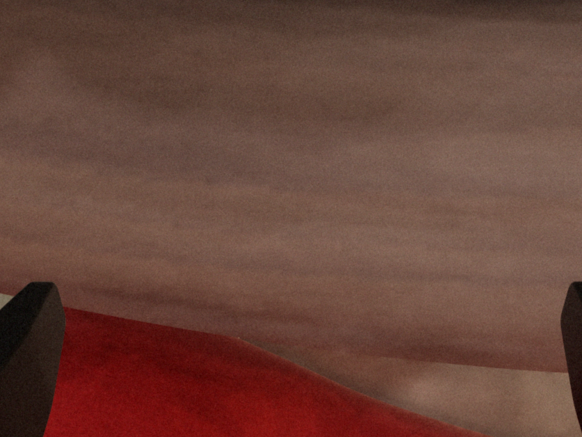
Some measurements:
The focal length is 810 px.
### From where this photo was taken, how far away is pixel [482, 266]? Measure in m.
0.222 m

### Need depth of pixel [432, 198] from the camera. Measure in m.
0.218 m

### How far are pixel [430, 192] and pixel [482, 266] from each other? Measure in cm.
2.6 cm

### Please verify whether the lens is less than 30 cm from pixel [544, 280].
yep

